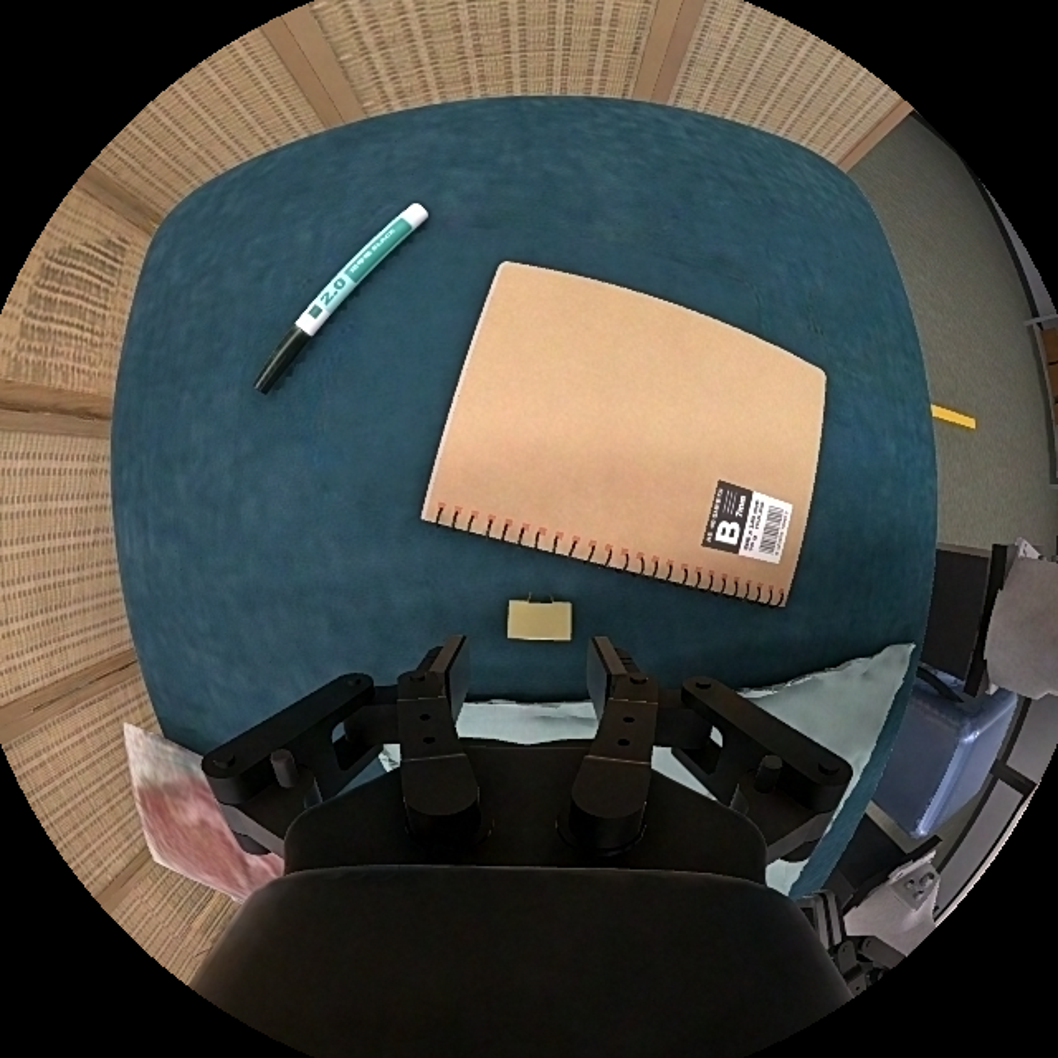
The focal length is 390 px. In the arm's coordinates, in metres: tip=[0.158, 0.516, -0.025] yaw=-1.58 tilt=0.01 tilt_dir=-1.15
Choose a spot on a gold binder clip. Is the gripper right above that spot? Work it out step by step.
Gold binder clip: at (526, 622)
Where the gripper would land: (528, 624)
Error right in the picture: about -0.001 m
Error up in the picture: about 0.001 m
Picture right, in the arm's axes = (cos(yaw), sin(yaw)) = (cos(-1.58), sin(-1.58)) = (-0.009, -1.000)
Picture up, in the arm's axes = (-sin(yaw), cos(yaw)) = (1.000, -0.009)
Move = error right * picture right + error up * picture up = -0.001 * (-0.009, -1.000) + 0.001 * (1.000, -0.009) = (0.001, 0.001) m
New position = tip + move = (0.158, 0.516) + (0.001, 0.001) = (0.159, 0.517) m
Length of the move = sqrt(0.001^2 + 0.001^2) = 0.001 m
Lined up (within 0.02 m)? 0.001 < 0.02, so yes
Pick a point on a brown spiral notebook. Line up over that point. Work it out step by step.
Brown spiral notebook: at (637, 410)
Where the gripper would land: (528, 624)
Error right in the picture: about 0.054 m
Error up in the picture: about 0.109 m
Picture right, in the arm's axes = (cos(yaw), sin(yaw)) = (cos(-1.58), sin(-1.58)) = (-0.009, -1.000)
Picture up, in the arm's axes = (-sin(yaw), cos(yaw)) = (1.000, -0.009)
Move = error right * picture right + error up * picture up = 0.054 * (-0.009, -1.000) + 0.109 * (1.000, -0.009) = (0.109, -0.055) m
New position = tip + move = (0.158, 0.516) + (0.109, -0.055) = (0.267, 0.461) m
Length of the move = sqrt(0.109^2 + (-0.055)^2) = 0.122 m
Lined up before the move (within 0.02 m)? 0.122 >= 0.02, so no
